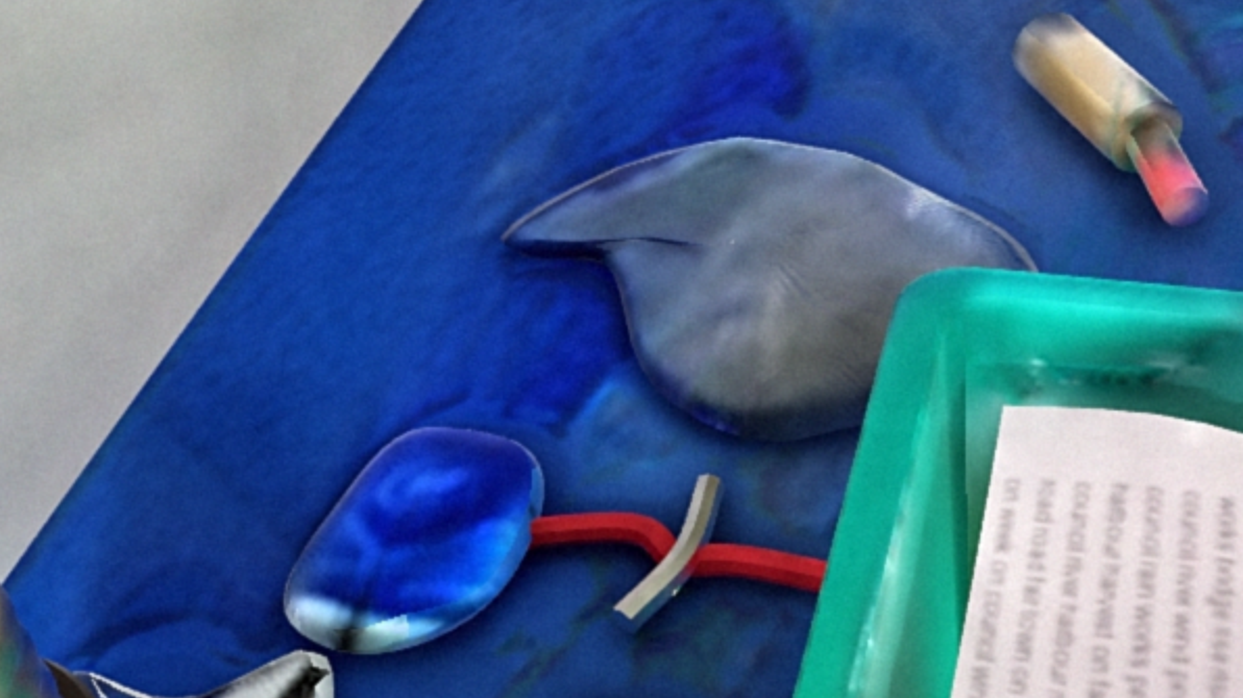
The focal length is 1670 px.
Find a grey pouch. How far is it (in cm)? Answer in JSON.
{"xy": [787, 334], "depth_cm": 59.4}
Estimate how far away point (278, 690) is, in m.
0.484
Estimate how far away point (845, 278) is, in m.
0.624
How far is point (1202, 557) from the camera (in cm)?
31.6
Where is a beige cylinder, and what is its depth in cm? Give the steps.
Pixel: (1116, 109)
Opposite edges: (1091, 143), (1151, 85)
Apparent size = sqrt((1151 - 1091)^2 + (143 - 85)^2) = 83 px
Physical size ≈ 3.2 cm
Distance = focal length * physical size / apparent size = 1670 * 3.2 / 83 = 64.4 cm
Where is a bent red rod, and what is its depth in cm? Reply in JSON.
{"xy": [733, 561], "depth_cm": 52.0}
